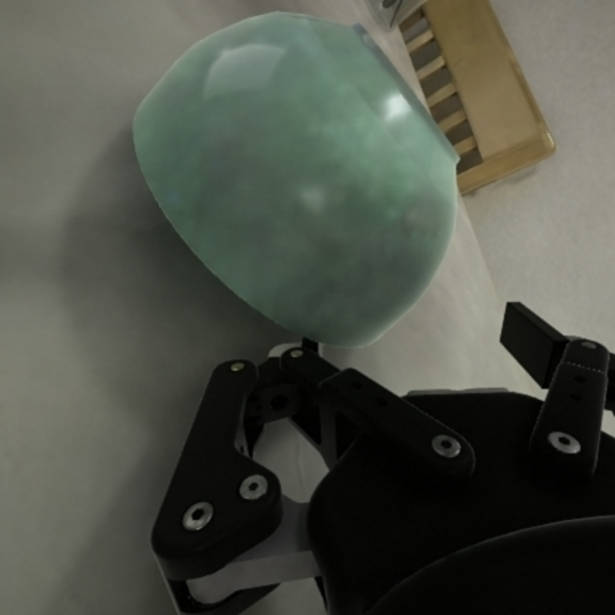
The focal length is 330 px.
How far back from the lens is the chair at pixel (504, 107)? Give it in millimetres. Return JSON.
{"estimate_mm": 562}
What does the mint green bowl at pixel (340, 162) measure across? Give it in millimetres. Return JSON.
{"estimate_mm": 112}
So how far away from us is the mint green bowl at pixel (340, 162) in this picture? Give it in millimetres. Return JSON.
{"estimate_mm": 92}
